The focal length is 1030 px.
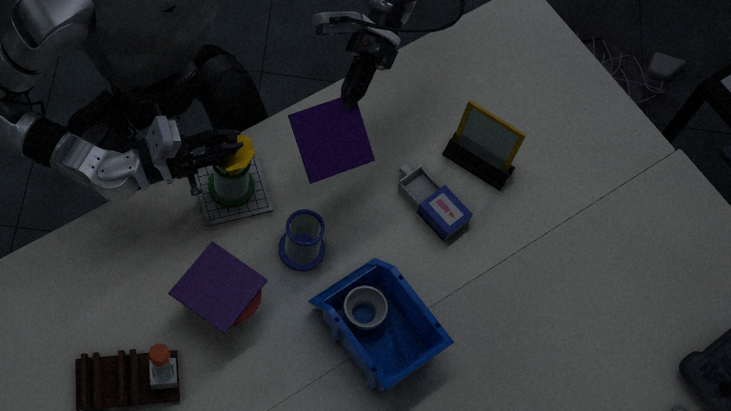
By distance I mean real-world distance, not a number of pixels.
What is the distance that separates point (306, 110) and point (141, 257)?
0.35 meters

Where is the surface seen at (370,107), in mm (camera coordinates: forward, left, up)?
(1680, -9, 159)

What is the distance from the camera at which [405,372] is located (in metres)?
1.42

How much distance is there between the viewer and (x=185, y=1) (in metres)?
1.39

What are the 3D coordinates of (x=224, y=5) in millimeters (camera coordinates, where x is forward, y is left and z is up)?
(2636, 361, 512)

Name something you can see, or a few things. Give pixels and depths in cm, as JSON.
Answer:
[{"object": "rack", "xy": [124, 381], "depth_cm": 141.2}, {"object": "cover", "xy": [210, 287], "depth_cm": 143.4}, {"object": "jar", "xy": [305, 230], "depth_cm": 154.9}]

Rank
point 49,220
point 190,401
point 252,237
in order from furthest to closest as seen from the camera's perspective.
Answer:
point 49,220 > point 252,237 > point 190,401

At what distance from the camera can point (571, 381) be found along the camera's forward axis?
1.52m

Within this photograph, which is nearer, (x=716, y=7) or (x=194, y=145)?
(x=194, y=145)

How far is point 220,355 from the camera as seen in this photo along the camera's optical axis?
1.47m

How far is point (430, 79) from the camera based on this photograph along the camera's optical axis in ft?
5.63

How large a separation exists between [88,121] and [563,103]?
78.8cm

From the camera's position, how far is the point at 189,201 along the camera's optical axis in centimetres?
157.1

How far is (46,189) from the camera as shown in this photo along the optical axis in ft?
7.75

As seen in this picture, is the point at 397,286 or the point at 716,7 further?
the point at 716,7

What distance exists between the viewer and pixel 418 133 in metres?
1.67

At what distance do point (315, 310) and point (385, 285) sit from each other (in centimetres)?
10.9

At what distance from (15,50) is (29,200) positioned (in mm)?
1064
